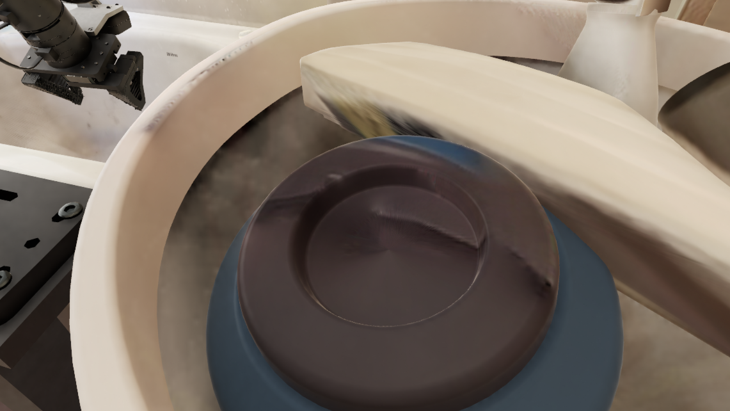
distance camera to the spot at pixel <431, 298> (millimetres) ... 121
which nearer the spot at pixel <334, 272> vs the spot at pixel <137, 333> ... spot at pixel <137, 333>
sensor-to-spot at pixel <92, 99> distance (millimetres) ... 739
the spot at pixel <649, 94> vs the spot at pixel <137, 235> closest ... spot at pixel <137, 235>
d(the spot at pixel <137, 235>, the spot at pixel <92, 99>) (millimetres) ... 750
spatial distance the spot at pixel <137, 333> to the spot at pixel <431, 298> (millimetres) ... 73
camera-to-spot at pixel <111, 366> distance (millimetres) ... 85
